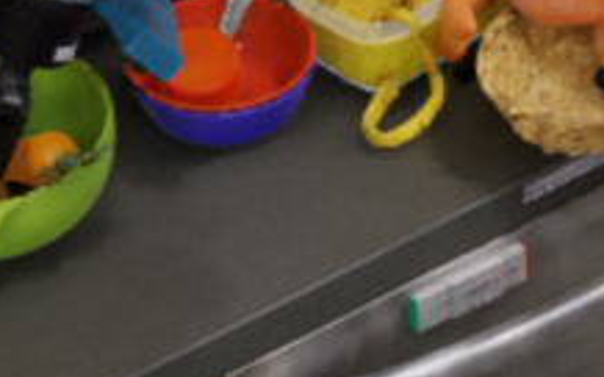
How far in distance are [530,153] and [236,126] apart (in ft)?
0.69

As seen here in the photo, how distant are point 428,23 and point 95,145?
0.26 m

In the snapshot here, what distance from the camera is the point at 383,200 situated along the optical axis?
2.76 metres

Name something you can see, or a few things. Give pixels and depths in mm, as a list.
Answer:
- yellow plastic tub [339,40]: 2832 mm

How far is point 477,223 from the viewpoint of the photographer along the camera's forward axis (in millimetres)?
2762

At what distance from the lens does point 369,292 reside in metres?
2.73

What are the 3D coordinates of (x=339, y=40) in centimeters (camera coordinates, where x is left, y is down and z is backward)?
(-2.7, -10.8, -283.2)

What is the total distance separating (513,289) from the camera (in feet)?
9.26

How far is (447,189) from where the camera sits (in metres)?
2.77

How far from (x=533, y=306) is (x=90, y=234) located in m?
0.34

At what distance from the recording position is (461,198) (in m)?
2.76

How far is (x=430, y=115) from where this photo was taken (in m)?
2.81

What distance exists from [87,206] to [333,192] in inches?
7.29

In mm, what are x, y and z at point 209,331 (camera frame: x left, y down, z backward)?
(64, 98, -2665)

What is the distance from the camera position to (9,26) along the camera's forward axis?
8.654 feet
